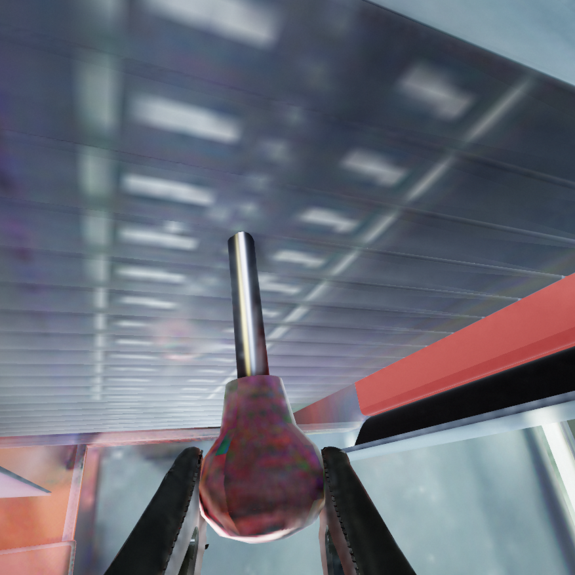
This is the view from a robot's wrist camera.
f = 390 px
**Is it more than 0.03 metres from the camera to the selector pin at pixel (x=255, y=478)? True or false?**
True.

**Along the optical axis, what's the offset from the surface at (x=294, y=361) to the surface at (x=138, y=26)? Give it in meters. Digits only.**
-0.176

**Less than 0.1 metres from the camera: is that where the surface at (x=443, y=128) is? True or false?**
True.

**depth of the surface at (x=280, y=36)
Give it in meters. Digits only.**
0.063

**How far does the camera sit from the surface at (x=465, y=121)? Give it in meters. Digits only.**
0.086

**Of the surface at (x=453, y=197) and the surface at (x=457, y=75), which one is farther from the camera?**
surface at (x=453, y=197)

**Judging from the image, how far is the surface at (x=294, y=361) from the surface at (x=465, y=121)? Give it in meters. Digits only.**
0.173

